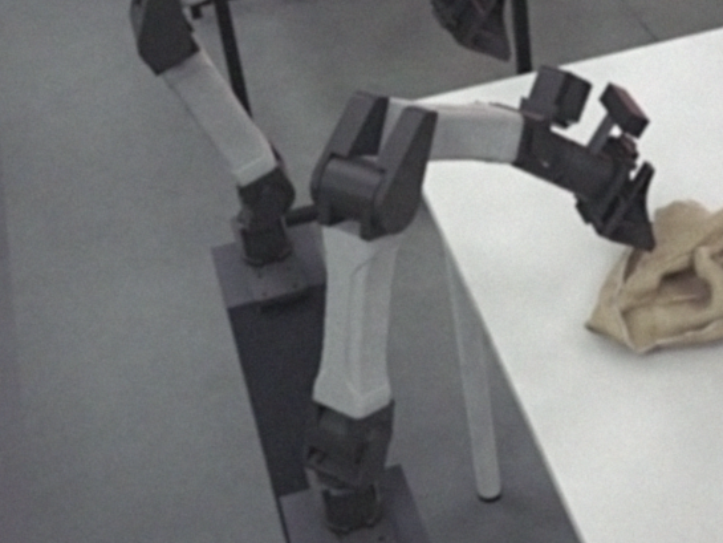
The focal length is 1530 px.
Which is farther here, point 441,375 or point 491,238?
point 441,375

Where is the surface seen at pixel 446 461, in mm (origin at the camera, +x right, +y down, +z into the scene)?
(157, 350, 2821)

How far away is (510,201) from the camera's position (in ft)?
6.833

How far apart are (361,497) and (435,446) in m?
1.274

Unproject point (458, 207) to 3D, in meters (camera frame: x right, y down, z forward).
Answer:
(0.133, -0.087, 2.088)

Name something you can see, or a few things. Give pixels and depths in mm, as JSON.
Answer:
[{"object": "brown towel", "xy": [707, 266], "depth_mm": 1788}]

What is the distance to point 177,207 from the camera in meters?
3.603

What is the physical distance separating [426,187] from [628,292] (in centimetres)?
43.1

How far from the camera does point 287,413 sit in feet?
6.941

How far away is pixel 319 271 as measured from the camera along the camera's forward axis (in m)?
2.021

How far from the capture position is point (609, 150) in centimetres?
175.5

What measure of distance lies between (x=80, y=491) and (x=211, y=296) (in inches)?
23.26

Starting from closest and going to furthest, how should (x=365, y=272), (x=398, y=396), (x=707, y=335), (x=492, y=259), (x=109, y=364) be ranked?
(x=365, y=272)
(x=707, y=335)
(x=492, y=259)
(x=398, y=396)
(x=109, y=364)

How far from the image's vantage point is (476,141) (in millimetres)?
1573

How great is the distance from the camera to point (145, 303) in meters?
3.326

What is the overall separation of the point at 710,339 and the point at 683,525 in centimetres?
27.4

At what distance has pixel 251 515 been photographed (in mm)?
2780

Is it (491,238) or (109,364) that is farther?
(109,364)
